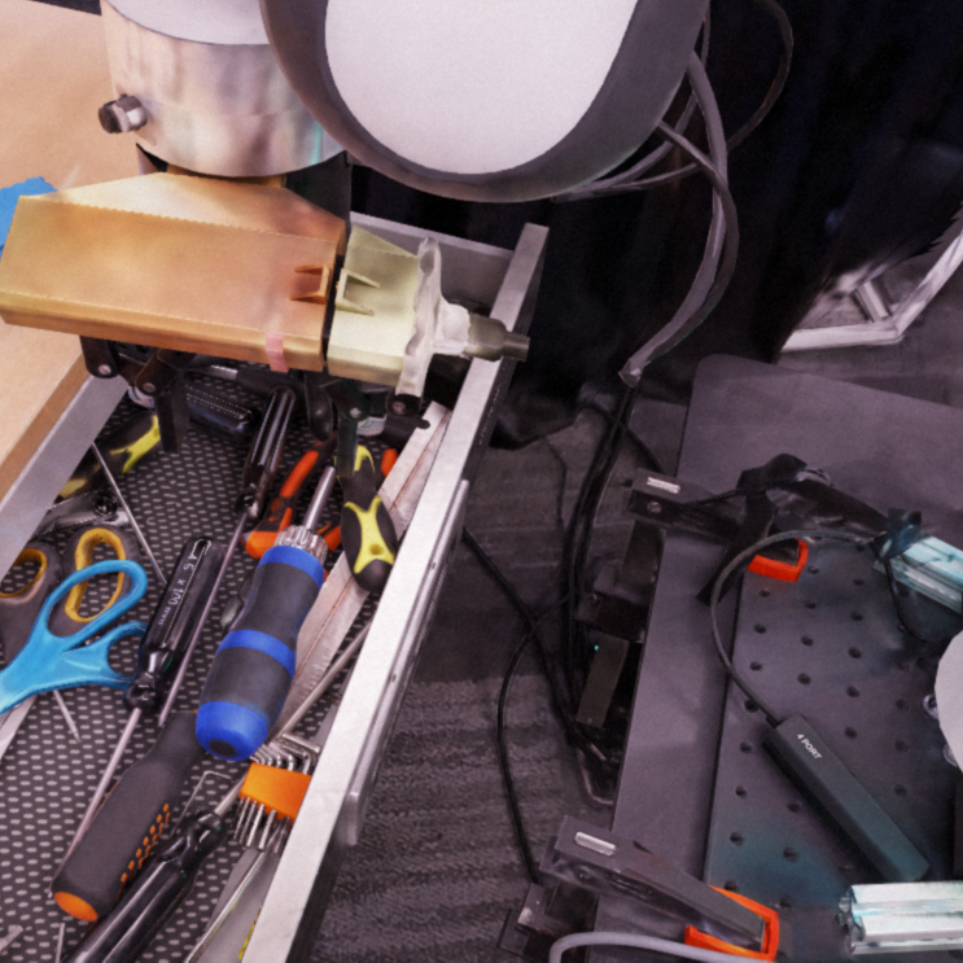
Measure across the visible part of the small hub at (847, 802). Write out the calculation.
Real size ≈ 2.6 cm
Opposite edges: (824, 822), (864, 788)
Size in pixels = √((864 − 824)² + (822 − 788)²) = 52 px
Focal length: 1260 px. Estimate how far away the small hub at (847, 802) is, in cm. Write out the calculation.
Distance = focal length × real size ÷ size in pixels = 1260 × 2.6 ÷ 52 = 63.0 cm
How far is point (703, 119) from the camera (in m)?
1.580
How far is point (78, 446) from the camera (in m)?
0.645
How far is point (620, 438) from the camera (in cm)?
184.8
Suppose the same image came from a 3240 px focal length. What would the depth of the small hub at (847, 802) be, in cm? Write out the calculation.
Distance = focal length × real size ÷ size in pixels = 3240 × 2.6 ÷ 52 = 162.0 cm
